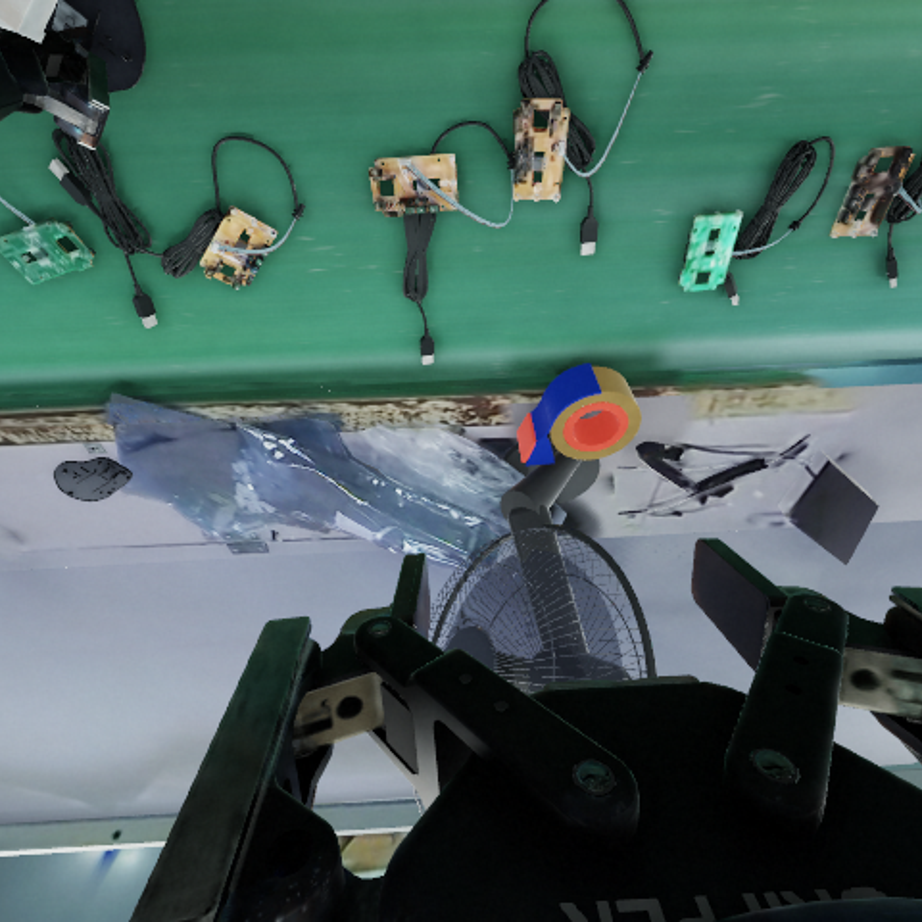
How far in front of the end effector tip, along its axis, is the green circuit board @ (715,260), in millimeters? 359 millimeters or so.
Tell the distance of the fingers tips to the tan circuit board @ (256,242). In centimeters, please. 44.0 centimeters, roughly.
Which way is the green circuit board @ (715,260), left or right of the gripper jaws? Should be right.
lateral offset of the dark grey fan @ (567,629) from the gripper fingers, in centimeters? 6.7 centimeters right, more or less.
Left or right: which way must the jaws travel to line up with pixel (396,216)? Left.
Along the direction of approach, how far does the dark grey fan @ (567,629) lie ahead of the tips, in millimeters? The dark grey fan @ (567,629) is 248 millimeters ahead.
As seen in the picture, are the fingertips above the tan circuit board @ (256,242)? No.
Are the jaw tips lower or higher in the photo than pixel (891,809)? The jaw tips are higher in the photo.
